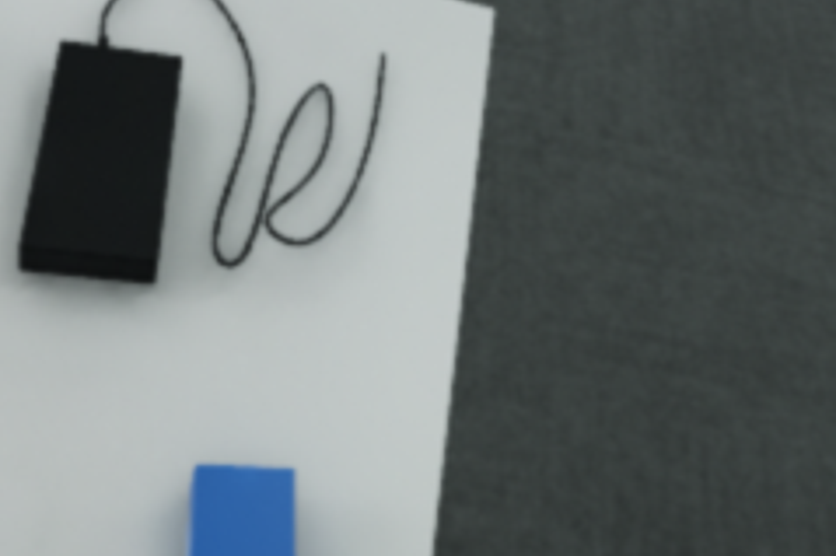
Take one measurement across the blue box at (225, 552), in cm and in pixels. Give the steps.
Physical size ≈ 6.3 cm
Endpoints: (185, 552), (296, 552)
Size in pixels = 296 − 185 = 111 px
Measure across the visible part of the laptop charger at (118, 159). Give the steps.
Physical size ≈ 8.9 cm
Endpoints: (38, 150), (170, 166)
Size in pixels = √((170 − 38)² + (166 − 150)²) = 133 px
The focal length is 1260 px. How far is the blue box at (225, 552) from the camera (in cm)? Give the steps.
Depth = focal length × physical size / size in pixels = 1260 × 6.3 / 111 = 71.5 cm
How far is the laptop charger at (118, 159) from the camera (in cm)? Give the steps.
Depth = focal length × physical size / size in pixels = 1260 × 8.9 / 133 = 84.3 cm
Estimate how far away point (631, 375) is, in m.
1.796
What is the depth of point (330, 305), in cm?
87.1
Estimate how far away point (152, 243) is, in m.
0.834
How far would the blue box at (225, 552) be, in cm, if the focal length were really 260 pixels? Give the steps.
Depth = focal length × physical size / size in pixels = 260 × 6.3 / 111 = 14.8 cm
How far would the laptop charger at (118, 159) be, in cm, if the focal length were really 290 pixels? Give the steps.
Depth = focal length × physical size / size in pixels = 290 × 8.9 / 133 = 19.4 cm
